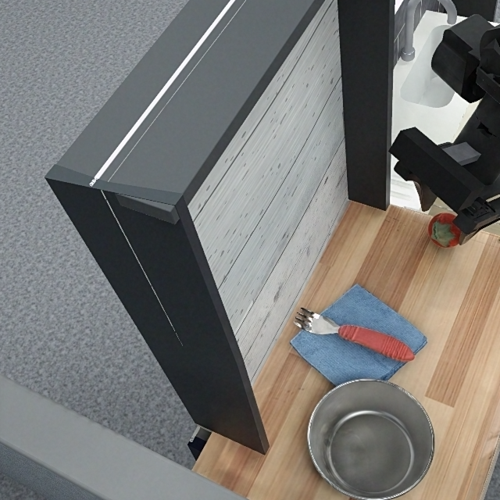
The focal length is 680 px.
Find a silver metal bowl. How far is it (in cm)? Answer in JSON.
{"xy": [366, 435], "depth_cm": 69.8}
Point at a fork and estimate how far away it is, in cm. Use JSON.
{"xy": [398, 351], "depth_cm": 72.3}
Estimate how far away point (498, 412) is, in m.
0.692
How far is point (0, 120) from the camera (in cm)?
197.0
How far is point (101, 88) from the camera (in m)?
1.981
